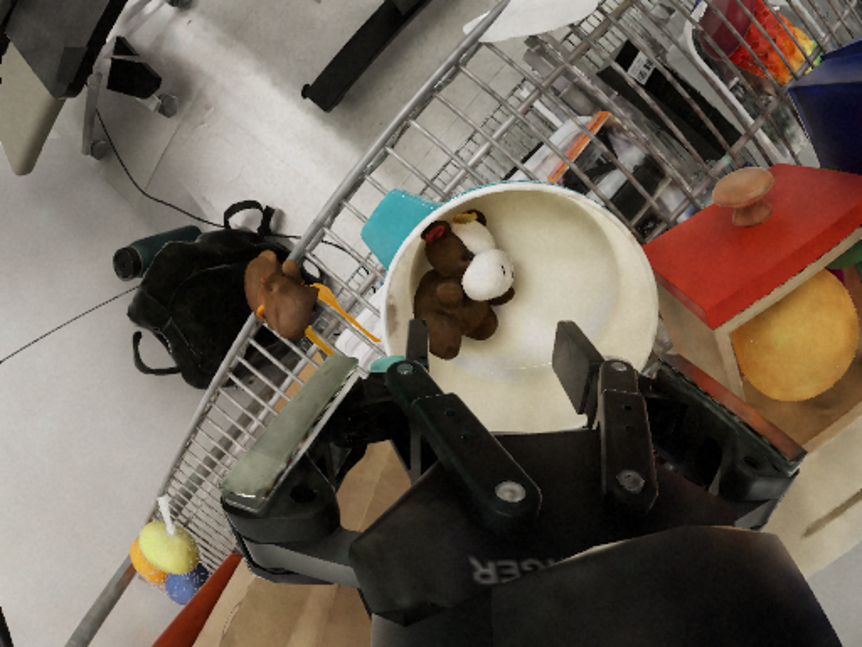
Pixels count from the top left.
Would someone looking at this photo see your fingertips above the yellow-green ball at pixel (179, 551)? Yep
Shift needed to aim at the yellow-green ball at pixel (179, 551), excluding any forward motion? Left 11.8 inches / down 11.6 inches
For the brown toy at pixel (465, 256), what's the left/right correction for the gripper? Left 0.3 inches
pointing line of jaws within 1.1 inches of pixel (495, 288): Yep
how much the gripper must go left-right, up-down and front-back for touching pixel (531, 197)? Right 1.2 inches / up 2.0 inches / forward 2.4 inches
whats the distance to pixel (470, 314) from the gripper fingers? 1.4 inches
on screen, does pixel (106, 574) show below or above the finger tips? Below
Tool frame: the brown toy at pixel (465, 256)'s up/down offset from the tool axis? Up 1.0 inches
